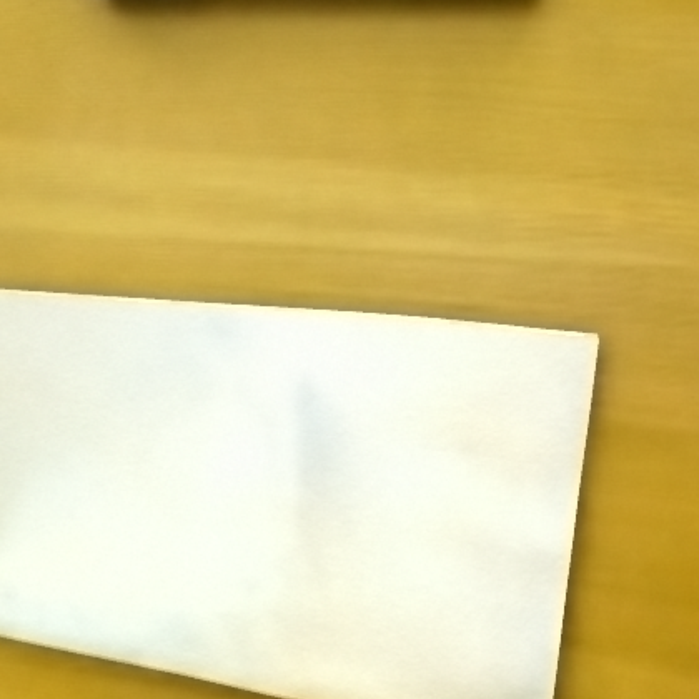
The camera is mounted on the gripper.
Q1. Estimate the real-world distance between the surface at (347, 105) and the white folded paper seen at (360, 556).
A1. 0.136 m

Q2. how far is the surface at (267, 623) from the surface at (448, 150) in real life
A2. 0.149 m

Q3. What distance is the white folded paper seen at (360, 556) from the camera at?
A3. 0.249 m

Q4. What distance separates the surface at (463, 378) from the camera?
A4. 0.250 m

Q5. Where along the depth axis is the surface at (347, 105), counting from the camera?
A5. 0.272 m

